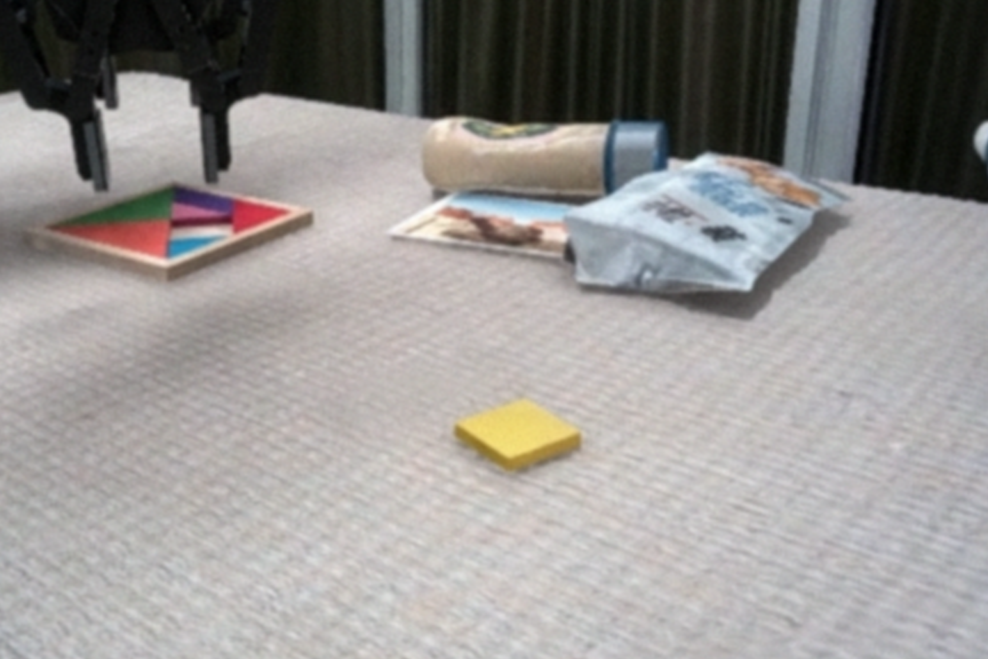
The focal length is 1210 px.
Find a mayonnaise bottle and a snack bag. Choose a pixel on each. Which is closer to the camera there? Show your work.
Mayonnaise bottle: pixel (449, 161), depth ≈ 77.0 cm
Snack bag: pixel (710, 227), depth ≈ 63.2 cm
Depths: 63.2 < 77.0
Closer to the camera: snack bag
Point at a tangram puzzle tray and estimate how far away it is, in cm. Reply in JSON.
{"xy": [234, 243], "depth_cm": 68.1}
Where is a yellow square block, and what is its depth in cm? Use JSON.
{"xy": [513, 440], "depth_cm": 46.1}
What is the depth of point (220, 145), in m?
0.604
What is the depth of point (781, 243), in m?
0.643
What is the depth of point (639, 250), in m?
0.618
